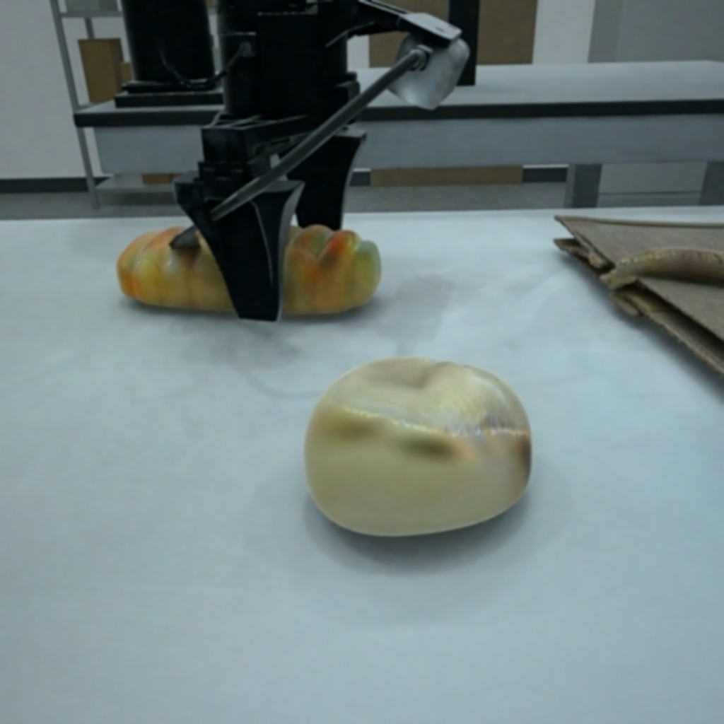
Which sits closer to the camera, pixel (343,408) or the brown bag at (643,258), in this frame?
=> Pixel (343,408).
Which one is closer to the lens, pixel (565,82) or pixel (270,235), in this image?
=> Pixel (270,235).
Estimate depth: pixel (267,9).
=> 28.9 centimeters.
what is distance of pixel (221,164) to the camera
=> 27.8 centimeters.
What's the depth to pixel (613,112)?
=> 53.6 centimeters.
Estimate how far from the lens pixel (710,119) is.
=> 55.0 centimeters.
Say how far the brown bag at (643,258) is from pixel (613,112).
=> 25.5 centimeters.
